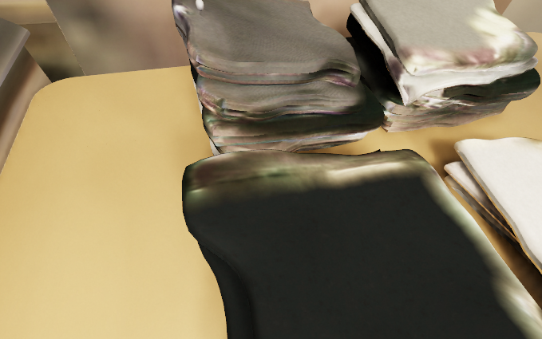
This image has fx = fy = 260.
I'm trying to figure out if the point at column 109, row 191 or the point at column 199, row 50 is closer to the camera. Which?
the point at column 199, row 50
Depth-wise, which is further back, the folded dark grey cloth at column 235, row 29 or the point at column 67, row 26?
the point at column 67, row 26
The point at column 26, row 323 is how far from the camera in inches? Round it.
6 in
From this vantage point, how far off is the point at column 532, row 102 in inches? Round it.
14 in
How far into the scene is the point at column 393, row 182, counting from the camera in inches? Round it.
7 in
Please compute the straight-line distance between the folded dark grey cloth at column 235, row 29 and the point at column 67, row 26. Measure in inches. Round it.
10 in
